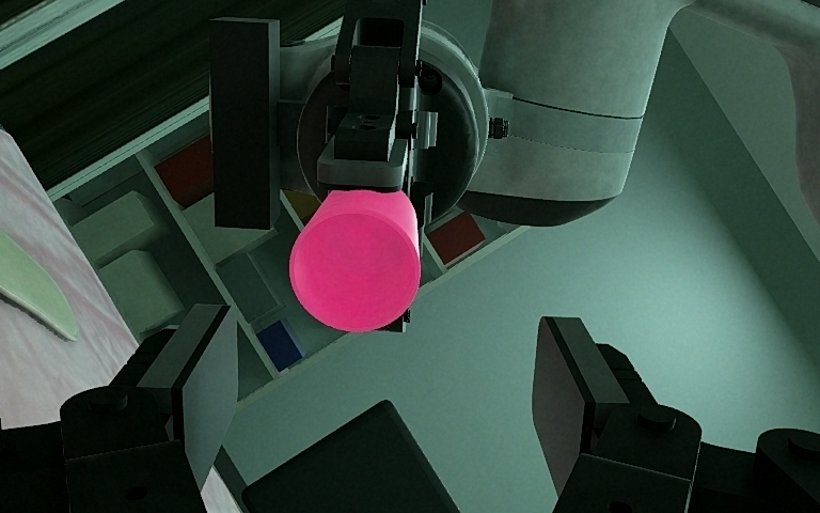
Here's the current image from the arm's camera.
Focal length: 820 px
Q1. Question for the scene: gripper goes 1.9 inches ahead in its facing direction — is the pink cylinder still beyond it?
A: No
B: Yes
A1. B

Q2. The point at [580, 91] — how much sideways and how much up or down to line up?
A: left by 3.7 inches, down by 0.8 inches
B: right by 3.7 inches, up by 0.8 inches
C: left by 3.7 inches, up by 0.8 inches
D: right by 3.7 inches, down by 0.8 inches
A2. B

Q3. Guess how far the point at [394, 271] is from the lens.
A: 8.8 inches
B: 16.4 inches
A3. A

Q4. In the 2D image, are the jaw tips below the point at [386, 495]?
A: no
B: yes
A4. A

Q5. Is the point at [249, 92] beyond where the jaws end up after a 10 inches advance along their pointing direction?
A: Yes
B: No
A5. B

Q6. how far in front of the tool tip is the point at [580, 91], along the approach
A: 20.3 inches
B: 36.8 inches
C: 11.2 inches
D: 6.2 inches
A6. C

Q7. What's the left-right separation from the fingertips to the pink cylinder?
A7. Left by 0.6 inches.

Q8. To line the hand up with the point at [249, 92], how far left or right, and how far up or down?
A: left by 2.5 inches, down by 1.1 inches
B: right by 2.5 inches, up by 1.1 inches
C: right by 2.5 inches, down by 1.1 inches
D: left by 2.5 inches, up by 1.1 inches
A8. D

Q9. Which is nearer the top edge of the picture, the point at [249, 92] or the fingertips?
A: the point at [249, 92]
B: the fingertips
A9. A

